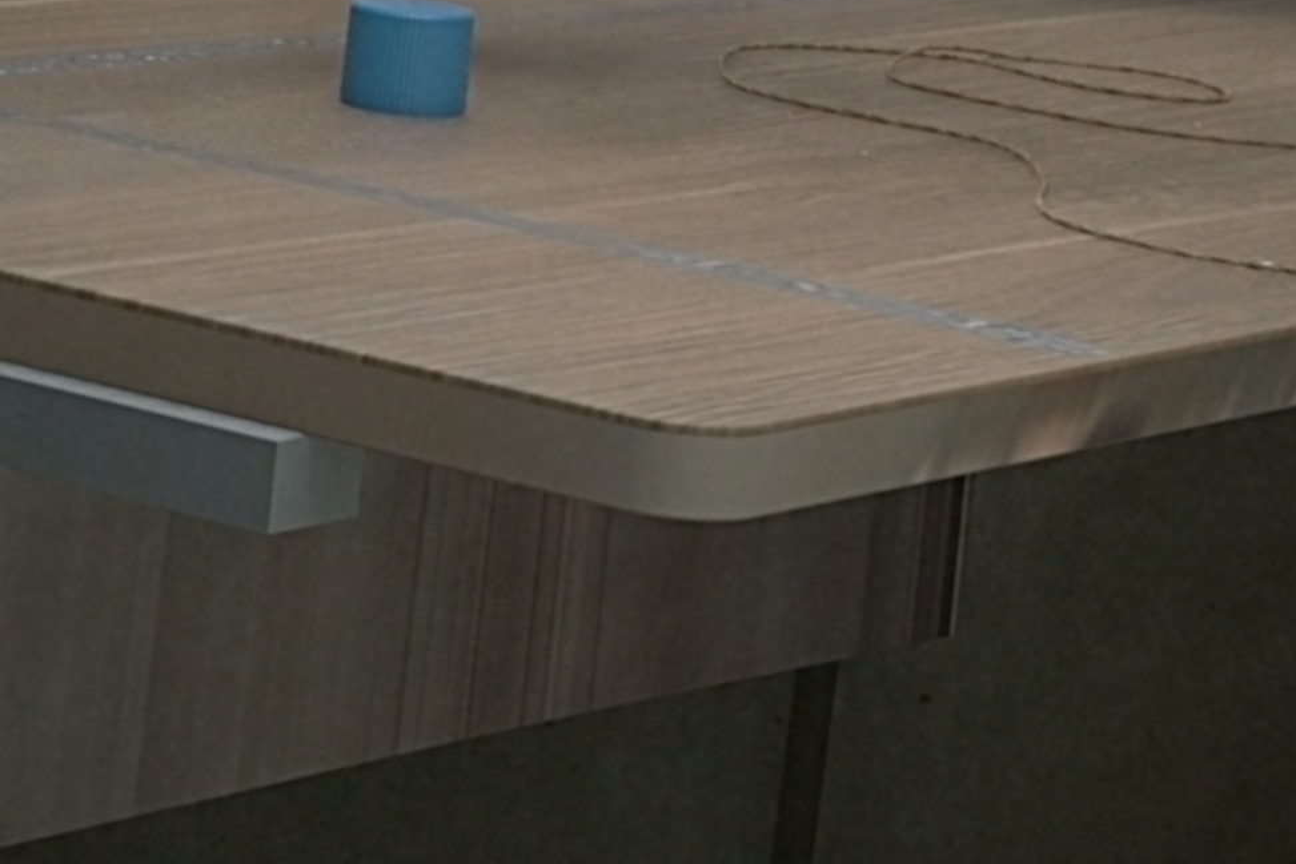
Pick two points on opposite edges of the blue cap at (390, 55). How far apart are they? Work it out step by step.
Physical size: about 4.1 cm
Opposite edges: (345, 50), (471, 64)
Size in the image = sqrt((471 - 345)^2 + (64 - 50)^2) = 127 px
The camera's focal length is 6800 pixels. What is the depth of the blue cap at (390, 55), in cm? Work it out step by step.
Distance = focal length * physical size / size in the image = 6800 * 4.1 / 127 = 219.5 cm
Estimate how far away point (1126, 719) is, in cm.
336.1
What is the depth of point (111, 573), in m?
2.778
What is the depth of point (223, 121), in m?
2.145
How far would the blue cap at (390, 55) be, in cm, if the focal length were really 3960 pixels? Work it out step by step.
Distance = focal length * physical size / size in the image = 3960 * 4.1 / 127 = 127.8 cm
